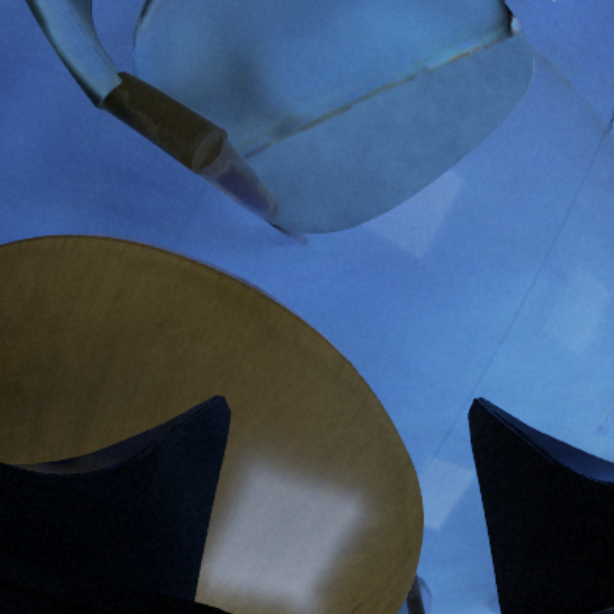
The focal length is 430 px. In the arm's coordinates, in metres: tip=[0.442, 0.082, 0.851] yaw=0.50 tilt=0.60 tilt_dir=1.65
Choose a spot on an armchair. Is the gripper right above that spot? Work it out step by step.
Armchair: pixel (248, 41)
Where the gripper would land: (255, 243)
Gap right in the picture ≈ -0.025 m
Gap up in the picture ≈ 0.254 m
Picture right, in the arm's axes = (cos(yaw), sin(yaw)) = (cos(0.50), sin(0.50)) = (0.878, 0.479)
Picture up, in the arm's axes = (-sin(yaw), cos(yaw)) = (-0.479, 0.878)
Move = gap right × picture right + gap up × picture up = -0.025 × (0.878, 0.479) + 0.254 × (-0.479, 0.878) = (-0.144, 0.211) m
New position = tip + move = (0.442, 0.082) + (-0.144, 0.211) = (0.298, 0.293) m
Length of the move = √((-0.144)² + 0.211²) = 0.255 m
Lined up (within 0.02 m)? 0.255 ≥ 0.02, so no
